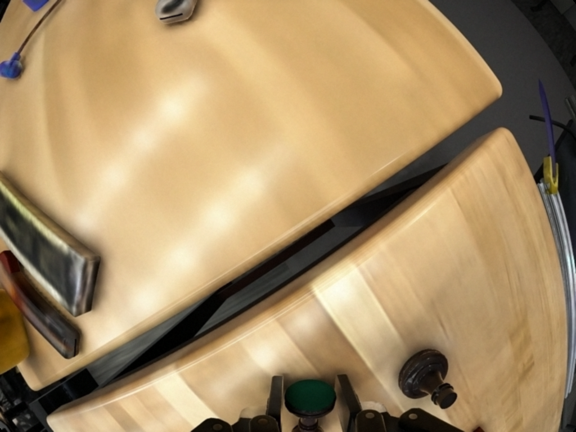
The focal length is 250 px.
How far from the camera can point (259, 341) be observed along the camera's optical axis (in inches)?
4.98

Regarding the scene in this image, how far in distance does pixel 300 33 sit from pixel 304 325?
18.6cm

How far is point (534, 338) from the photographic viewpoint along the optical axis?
0.410ft

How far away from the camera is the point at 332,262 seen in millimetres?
143

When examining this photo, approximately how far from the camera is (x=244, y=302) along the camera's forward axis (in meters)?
1.05

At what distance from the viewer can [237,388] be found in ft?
0.41

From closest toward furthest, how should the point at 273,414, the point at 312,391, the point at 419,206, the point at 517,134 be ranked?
the point at 273,414 → the point at 312,391 → the point at 419,206 → the point at 517,134

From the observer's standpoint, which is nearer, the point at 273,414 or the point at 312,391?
the point at 273,414

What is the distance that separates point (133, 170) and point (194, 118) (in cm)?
5.0

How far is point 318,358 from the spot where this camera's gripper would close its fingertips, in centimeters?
2.1

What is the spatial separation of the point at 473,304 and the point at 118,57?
1.059 feet

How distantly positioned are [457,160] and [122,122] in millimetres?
244

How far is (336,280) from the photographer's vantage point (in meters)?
0.13

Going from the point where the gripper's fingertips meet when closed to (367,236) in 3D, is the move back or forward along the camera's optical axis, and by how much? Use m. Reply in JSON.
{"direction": "forward", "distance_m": 0.023}

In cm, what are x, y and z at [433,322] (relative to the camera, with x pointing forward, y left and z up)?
(12.7, -9.2, -6.8)

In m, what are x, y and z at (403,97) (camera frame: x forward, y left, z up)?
(0.134, -0.074, 0.076)

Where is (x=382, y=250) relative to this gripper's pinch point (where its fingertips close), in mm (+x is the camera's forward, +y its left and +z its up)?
(8, -40, 83)

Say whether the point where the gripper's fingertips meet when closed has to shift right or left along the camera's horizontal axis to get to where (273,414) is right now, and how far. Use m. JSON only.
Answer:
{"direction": "left", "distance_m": 0.019}

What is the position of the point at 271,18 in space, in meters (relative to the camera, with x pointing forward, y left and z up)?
(0.137, 0.011, 0.141)

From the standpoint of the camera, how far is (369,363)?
12.6cm

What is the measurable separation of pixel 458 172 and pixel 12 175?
386 mm

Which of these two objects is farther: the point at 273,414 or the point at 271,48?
the point at 271,48

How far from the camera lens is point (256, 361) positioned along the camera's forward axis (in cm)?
12.6

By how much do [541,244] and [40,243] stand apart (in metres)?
0.39

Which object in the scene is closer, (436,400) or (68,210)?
(436,400)

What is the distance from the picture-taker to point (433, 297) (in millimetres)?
128

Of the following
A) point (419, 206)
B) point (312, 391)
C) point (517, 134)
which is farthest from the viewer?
point (517, 134)
